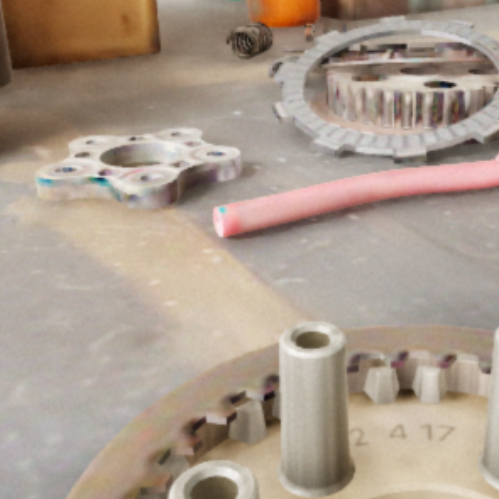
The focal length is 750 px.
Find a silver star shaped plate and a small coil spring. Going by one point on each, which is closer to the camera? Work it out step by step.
Silver star shaped plate: pixel (139, 185), depth ≈ 25.4 cm
Small coil spring: pixel (244, 36), depth ≈ 52.0 cm
Depths: 25.4 < 52.0
Answer: silver star shaped plate
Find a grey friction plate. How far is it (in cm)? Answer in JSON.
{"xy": [489, 129], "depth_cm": 30.3}
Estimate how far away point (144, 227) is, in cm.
24.2
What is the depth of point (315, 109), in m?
0.359
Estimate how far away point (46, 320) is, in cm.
18.8
